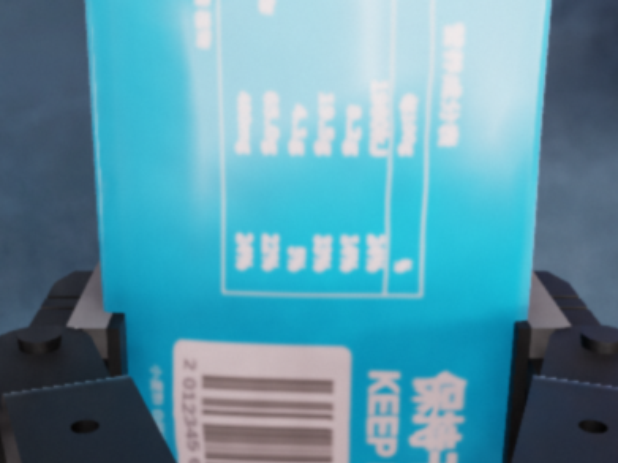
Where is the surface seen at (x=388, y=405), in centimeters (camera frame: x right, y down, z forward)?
(1.0, 2.2, 13.4)

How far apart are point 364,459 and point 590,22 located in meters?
0.276

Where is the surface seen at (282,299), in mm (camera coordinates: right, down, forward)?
(-3, 8, 129)

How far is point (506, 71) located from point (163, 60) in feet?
0.129

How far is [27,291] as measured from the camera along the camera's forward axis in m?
0.384

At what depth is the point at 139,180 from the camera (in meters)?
0.126

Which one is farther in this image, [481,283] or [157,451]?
[481,283]

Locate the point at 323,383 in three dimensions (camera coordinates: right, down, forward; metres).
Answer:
(0.002, 0.019, 0.132)

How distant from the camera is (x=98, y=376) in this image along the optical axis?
11.1cm

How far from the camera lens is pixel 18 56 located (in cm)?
35.7

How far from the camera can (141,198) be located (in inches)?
4.97

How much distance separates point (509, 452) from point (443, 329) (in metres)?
0.018

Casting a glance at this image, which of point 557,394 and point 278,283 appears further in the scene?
point 278,283

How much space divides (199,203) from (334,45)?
0.024 m

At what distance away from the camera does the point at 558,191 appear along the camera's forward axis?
1.293 ft

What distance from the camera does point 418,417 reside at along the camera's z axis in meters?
0.135

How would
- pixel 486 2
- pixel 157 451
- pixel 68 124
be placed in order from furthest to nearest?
pixel 68 124 → pixel 486 2 → pixel 157 451

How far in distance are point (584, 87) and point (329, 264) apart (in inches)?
10.93

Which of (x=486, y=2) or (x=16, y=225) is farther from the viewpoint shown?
(x=16, y=225)

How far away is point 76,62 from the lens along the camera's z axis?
360mm

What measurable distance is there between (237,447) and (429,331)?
1.15 inches

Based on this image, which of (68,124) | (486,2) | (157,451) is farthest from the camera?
(68,124)

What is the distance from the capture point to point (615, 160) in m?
0.393
